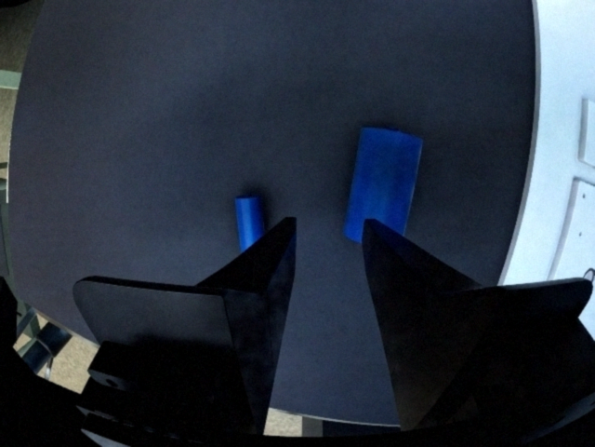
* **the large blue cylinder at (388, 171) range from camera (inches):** 5.2
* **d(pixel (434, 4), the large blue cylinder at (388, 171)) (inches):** 4.9
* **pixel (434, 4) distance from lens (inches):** 5.4
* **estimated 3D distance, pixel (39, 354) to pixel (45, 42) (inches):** 11.8
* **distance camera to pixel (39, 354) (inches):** 7.9
